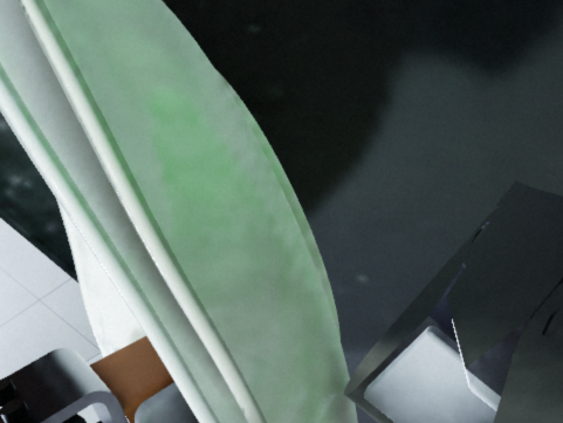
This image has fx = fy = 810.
Operator: What is the direct line distance between the spot at pixel (287, 315) and the pale plate at pixel (239, 266) (m)?
Robot: 0.015 meters
Operator: Estimate the distance between the camera and the pale plate at pixel (239, 266).
[A] 0.255 meters
[B] 0.130 meters
Robot: [B]
Operator: Tell me how far into the scene the spot at pixel (373, 45) sits, measured from the camera.
[A] 0.251 meters
[B] 0.176 meters
Robot: [A]
Operator: closer one? the spot at pixel (524, 169) / the spot at pixel (553, 357)
[A] the spot at pixel (553, 357)
[B] the spot at pixel (524, 169)
Robot: [A]
